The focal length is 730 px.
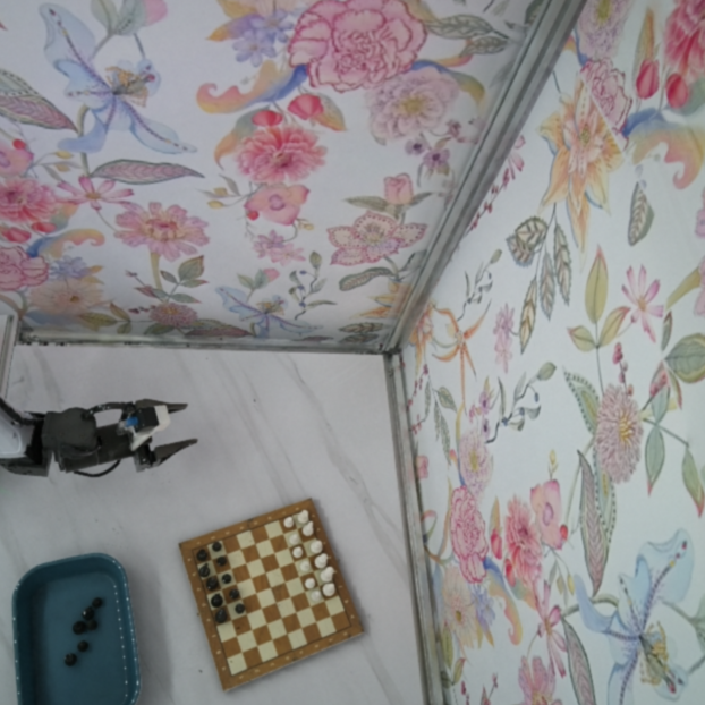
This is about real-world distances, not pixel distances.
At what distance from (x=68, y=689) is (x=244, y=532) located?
0.345m

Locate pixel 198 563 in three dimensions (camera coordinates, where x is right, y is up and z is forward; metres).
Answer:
(-0.251, -0.345, 1.194)

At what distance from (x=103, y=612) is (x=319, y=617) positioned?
1.114 ft

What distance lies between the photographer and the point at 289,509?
4.164 ft

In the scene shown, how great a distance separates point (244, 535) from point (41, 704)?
0.381 metres

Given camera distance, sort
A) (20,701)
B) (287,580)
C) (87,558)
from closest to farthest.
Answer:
(20,701), (87,558), (287,580)

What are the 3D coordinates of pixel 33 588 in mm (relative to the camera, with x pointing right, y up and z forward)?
(-493, -365, 1124)

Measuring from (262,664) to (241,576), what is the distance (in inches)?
5.47

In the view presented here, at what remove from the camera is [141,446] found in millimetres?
1118

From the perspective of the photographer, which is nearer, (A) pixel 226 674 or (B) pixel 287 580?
(A) pixel 226 674

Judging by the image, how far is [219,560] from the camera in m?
1.195

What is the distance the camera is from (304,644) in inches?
45.89

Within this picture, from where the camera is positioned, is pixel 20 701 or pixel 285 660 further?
pixel 285 660

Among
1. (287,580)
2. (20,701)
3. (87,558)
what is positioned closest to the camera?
(20,701)

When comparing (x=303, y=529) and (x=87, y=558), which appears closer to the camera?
(x=87, y=558)

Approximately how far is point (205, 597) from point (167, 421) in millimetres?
311

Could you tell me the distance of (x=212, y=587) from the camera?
117.3 centimetres

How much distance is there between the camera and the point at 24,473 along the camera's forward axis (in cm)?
107.7

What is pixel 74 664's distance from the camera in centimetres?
109.7

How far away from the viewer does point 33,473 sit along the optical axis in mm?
1078

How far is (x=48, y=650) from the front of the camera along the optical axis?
110.2 cm

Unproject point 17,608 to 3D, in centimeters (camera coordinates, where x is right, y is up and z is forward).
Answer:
(-49.2, -37.6, 106.8)

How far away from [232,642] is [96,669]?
0.205 m
